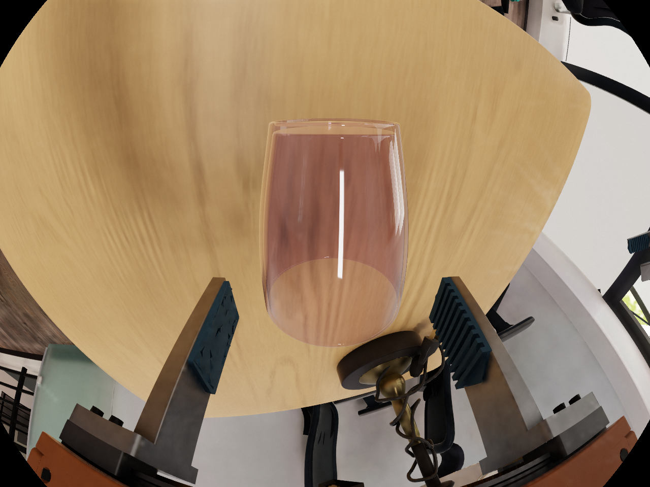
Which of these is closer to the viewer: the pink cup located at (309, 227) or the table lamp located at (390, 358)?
the pink cup
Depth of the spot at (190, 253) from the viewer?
roughly 5.9in
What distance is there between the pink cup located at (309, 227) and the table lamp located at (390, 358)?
roughly 10.3in
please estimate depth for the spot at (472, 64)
roughly 4.4in
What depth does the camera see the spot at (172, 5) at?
roughly 2.5in
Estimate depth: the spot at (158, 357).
roughly 8.6in
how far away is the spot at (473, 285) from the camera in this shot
roughly 11.3in
